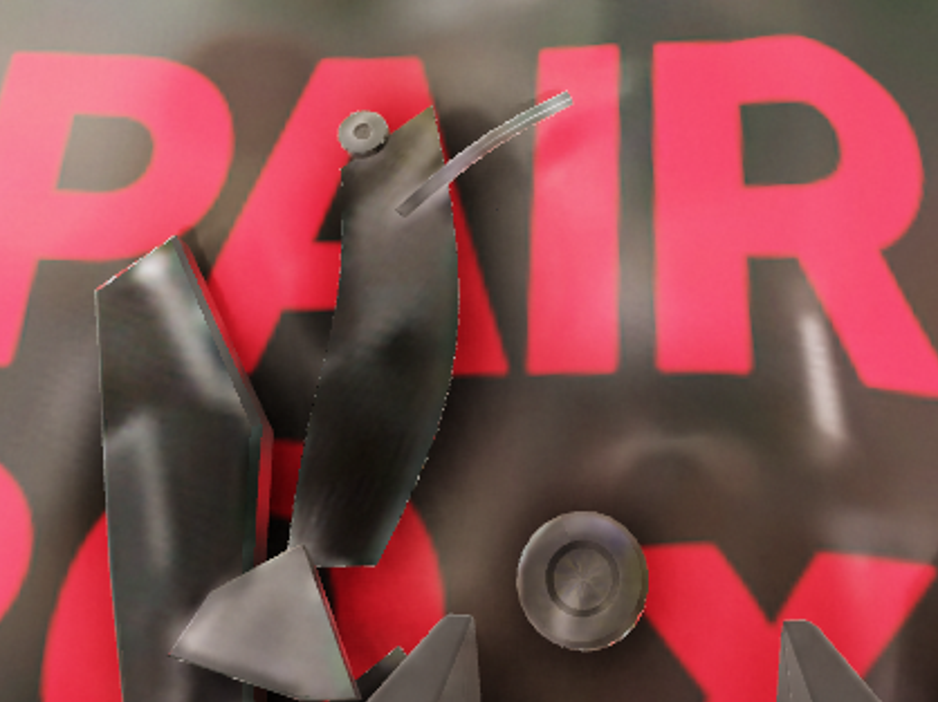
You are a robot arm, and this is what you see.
<question>fingers -> pixel <519, 353>: lateral, vertical, depth, in inches? Format: JSON Use signs: + is right and down and forward.</question>
<answer>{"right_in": -0.6, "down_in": -0.4, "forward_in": 1.9}</answer>
<question>How far in front of the tool tip does the small dark cylinder at <604, 595> sit along the gripper's pointing direction, ignoring sideways offset, in inches? Format: JSON</question>
<answer>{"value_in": 0.8}</answer>
<question>how far left-right is the small dark cylinder at <604, 595> relative to the hand
Use inches. Format: JSON Positive means right.</question>
<answer>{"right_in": -0.1}</answer>
